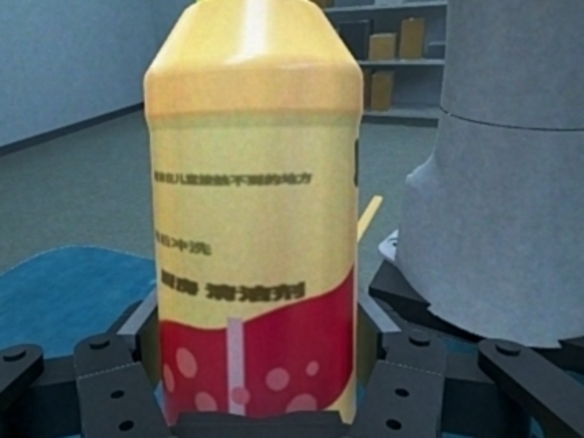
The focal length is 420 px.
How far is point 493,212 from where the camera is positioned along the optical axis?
278mm

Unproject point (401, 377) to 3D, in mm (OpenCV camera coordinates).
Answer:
(20, 29, 84)

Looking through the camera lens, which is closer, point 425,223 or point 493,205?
point 493,205

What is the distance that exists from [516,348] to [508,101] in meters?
0.19

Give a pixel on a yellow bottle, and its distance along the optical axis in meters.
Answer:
(249, 220), 0.093 meters

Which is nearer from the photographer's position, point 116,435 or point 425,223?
point 116,435

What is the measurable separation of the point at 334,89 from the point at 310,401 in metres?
0.07

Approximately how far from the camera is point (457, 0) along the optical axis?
0.25m

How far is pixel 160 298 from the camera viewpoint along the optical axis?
111 millimetres

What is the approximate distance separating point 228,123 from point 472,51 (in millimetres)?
219

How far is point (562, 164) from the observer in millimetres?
254

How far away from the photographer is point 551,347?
11.60 inches

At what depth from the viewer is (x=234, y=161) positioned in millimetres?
90

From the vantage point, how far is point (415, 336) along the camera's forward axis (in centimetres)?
10.7

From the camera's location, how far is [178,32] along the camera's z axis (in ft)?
0.31

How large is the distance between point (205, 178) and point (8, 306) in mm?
357

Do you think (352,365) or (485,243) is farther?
(485,243)

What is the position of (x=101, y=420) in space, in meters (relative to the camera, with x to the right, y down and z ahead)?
(-0.032, 0.033, 0.068)
